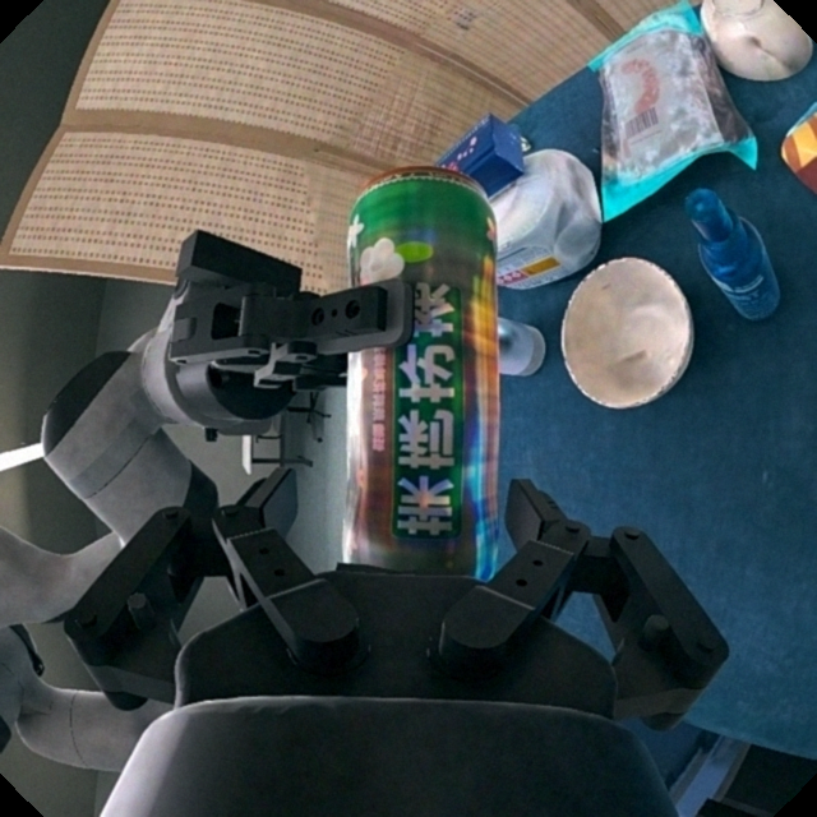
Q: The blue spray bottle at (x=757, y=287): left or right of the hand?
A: Right.
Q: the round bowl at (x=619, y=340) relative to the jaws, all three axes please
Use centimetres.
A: Right 19.2 cm / up 6.0 cm / forward 16.3 cm.
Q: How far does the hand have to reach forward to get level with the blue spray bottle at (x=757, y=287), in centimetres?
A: About 1.6 cm.
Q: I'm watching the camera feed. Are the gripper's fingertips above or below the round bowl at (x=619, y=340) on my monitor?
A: Below.
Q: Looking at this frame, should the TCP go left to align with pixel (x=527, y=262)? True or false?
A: False.
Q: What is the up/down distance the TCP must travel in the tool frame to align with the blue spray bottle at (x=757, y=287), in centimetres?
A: Up 10.3 cm.
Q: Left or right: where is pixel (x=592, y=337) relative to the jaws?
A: Right.
